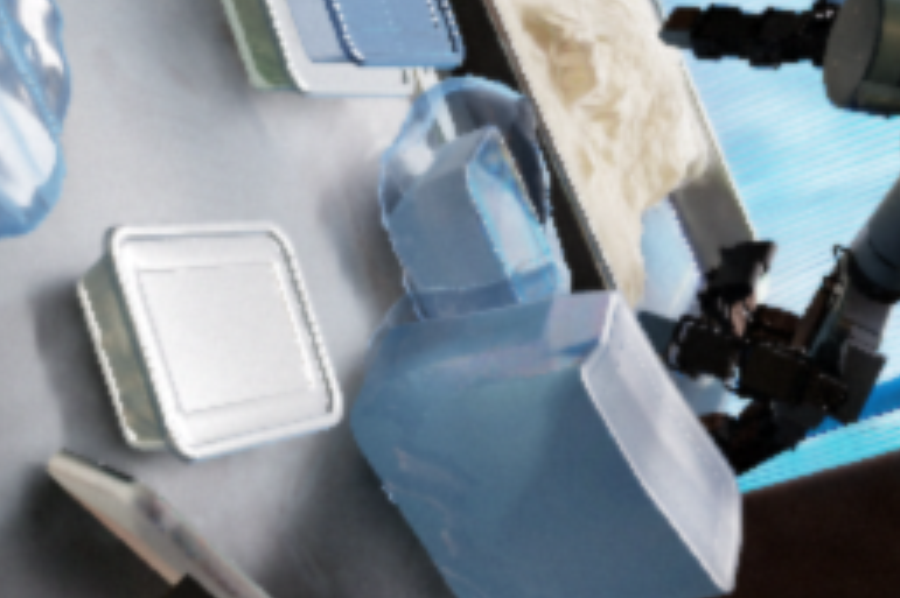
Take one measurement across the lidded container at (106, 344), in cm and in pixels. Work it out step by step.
Actual span ≈ 7.8 cm
Edges: (87, 272), (148, 450)
Apparent span = √((148 − 87)² + (450 − 272)²) = 188 px
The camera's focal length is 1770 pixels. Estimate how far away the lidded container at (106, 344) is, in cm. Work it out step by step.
Depth = focal length × actual span ÷ apparent span = 1770 × 7.8 ÷ 188 = 73.4 cm
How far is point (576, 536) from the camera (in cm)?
91.0
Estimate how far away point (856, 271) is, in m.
1.007
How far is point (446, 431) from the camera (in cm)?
89.1
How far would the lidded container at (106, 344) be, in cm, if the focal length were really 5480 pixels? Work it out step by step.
Depth = focal length × actual span ÷ apparent span = 5480 × 7.8 ÷ 188 = 227.4 cm
